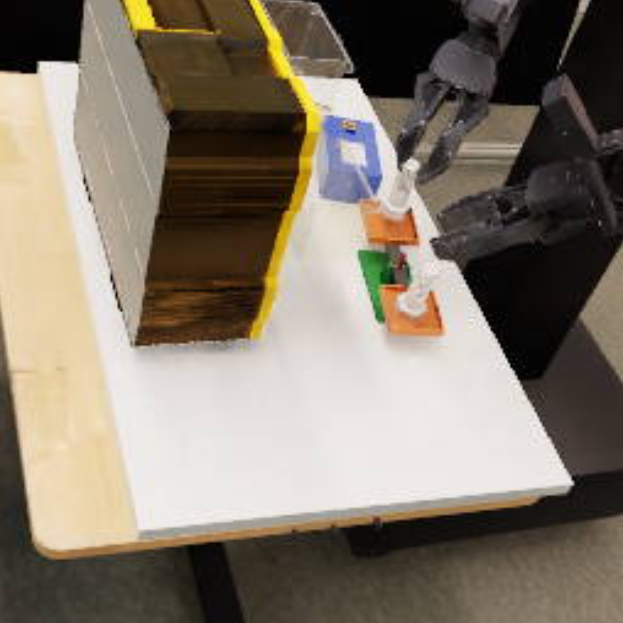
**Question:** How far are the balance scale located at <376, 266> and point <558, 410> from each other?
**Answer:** Roughly 2.0 ft

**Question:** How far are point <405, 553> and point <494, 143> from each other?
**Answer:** Roughly 4.7 ft

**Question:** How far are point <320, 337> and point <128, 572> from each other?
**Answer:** Roughly 2.1 ft

